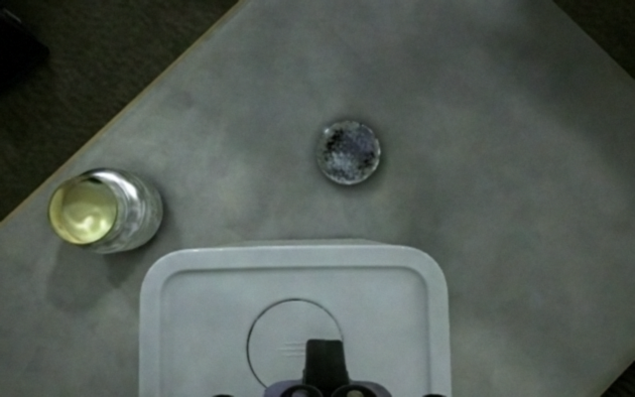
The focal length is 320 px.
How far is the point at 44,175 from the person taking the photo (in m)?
0.78

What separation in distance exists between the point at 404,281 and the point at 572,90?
32.1 centimetres

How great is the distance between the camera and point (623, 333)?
32.5 centimetres

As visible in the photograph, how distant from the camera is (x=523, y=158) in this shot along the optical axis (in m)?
0.33

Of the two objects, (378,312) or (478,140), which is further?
(478,140)

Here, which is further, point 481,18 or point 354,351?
point 481,18

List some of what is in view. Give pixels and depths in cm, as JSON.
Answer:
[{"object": "candle jar", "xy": [124, 201], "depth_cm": 27.7}, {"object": "round silver lid", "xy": [339, 144], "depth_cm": 32.0}]

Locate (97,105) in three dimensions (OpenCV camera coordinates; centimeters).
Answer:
(-54.1, -22.9, 78.5)

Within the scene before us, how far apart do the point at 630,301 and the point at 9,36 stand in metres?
1.15

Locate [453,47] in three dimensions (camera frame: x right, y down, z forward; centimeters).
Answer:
(14.5, -16.1, 33.8)

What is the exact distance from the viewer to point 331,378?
3.71 inches

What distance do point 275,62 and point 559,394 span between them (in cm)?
44.8

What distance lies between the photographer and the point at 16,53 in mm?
728

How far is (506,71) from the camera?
1.107 ft

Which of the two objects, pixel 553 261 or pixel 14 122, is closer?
pixel 553 261

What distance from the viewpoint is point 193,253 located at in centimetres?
16.6

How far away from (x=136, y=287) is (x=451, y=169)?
1.138ft

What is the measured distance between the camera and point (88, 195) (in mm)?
283
